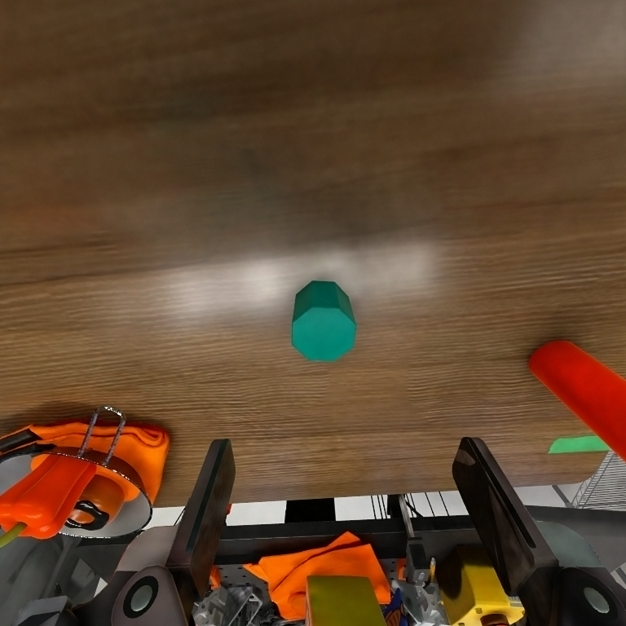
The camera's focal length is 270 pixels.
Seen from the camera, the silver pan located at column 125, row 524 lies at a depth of 27.8 centimeters.
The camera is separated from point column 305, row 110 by 14.2 centimeters.
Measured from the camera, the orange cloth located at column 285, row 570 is 34.5 centimeters away.
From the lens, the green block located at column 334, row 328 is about 15.7 centimeters away.
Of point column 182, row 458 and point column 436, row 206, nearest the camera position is point column 436, row 206.
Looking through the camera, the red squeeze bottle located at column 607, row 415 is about 15.7 centimeters away.
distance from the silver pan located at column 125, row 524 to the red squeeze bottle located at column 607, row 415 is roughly 41.3 centimeters
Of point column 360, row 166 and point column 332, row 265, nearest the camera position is point column 360, row 166.
